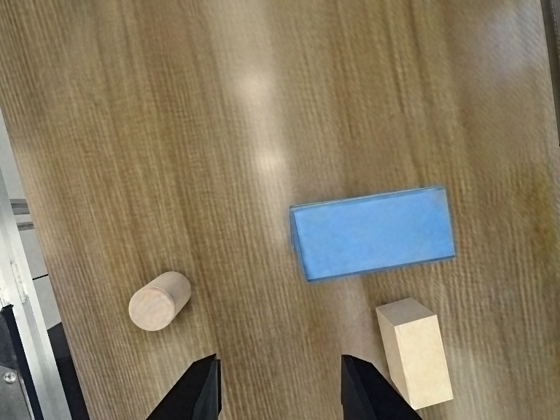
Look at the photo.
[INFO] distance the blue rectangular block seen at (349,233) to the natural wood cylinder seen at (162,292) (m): 0.12
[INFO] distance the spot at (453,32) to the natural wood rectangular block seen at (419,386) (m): 0.25
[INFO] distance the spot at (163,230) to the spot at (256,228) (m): 0.07
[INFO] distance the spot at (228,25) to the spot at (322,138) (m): 0.11
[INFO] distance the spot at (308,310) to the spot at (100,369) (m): 0.17
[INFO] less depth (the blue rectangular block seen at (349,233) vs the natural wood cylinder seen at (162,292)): blue rectangular block
